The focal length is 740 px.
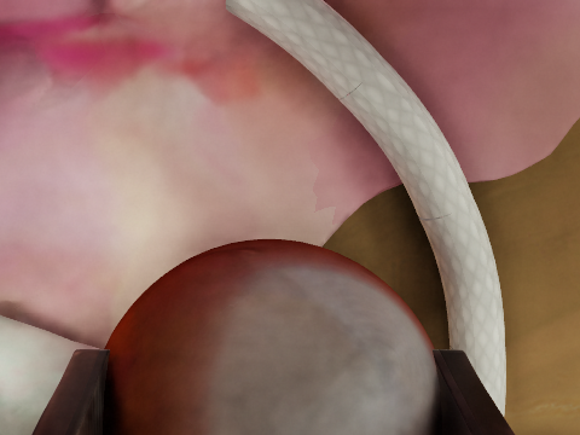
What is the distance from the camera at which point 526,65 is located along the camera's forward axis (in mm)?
171

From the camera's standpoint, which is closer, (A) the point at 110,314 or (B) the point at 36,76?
(B) the point at 36,76

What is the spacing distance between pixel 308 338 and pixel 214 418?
0.82 inches

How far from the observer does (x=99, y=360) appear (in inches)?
5.57

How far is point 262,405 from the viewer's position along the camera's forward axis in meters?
0.123

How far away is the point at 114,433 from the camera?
0.135 meters

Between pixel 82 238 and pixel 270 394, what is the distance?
0.249 feet

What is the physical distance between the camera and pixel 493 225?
184 mm

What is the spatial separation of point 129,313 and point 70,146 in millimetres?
40

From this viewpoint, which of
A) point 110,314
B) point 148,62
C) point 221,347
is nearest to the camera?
point 221,347

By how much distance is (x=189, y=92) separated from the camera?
170 mm

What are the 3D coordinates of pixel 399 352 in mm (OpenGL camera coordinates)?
(19, -23, -126)

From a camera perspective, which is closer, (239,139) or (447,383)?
(447,383)

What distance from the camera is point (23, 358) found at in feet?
0.559

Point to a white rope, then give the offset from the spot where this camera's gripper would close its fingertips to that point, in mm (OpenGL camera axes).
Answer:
[434, 174], offset (37, 43, -5)

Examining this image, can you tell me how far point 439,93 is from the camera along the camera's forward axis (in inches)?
6.77

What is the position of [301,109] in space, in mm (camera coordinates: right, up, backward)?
(3, 25, -172)

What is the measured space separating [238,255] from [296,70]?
0.157ft
